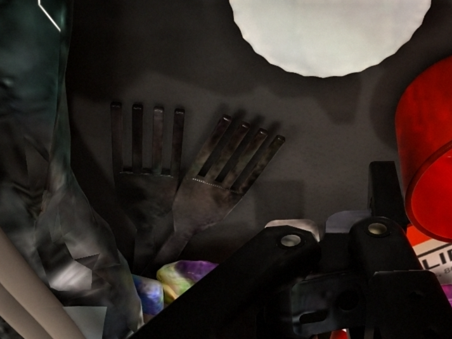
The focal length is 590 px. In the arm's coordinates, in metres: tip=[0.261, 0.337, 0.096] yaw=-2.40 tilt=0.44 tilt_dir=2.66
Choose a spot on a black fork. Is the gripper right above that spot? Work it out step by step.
Black fork: pixel (161, 187)
Where the gripper would land: (409, 112)
Gap right in the image ≈ -0.086 m
Gap up in the image ≈ -0.029 m
Image right, in the arm's axes = (cos(yaw), sin(yaw)) = (cos(-2.40), sin(-2.40)) = (-0.737, -0.675)
Image up, in the arm's axes = (-sin(yaw), cos(yaw)) = (0.675, -0.737)
Move = gap right × image right + gap up × image up = -0.086 × (-0.737, -0.675) + (-0.029) × (0.675, -0.737) = (0.044, 0.079) m
Goal = tip + move = (0.261, 0.337) + (0.044, 0.079) = (0.305, 0.416) m
Length of the move = √(0.044² + 0.079²) = 0.090 m
Lined up (within 0.02 m)? 0.090 ≥ 0.02, so no
